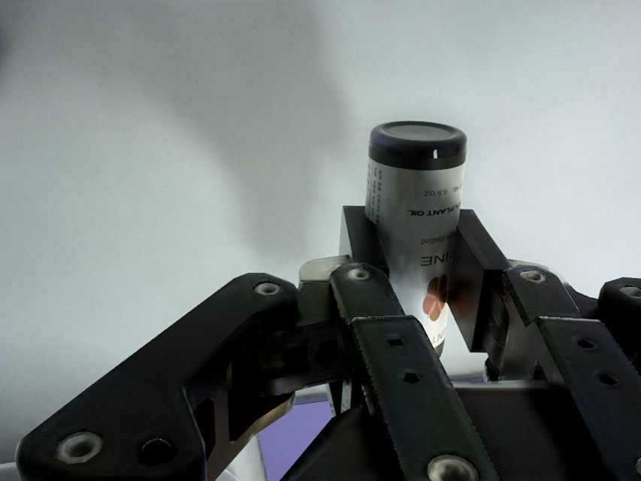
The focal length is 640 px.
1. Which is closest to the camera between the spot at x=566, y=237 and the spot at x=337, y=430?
the spot at x=337, y=430
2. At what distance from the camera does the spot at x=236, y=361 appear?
0.129m
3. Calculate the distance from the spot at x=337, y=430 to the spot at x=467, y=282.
0.066m
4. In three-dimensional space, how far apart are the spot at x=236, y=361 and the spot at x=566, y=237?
0.140m
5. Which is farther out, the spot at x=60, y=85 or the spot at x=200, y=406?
the spot at x=60, y=85
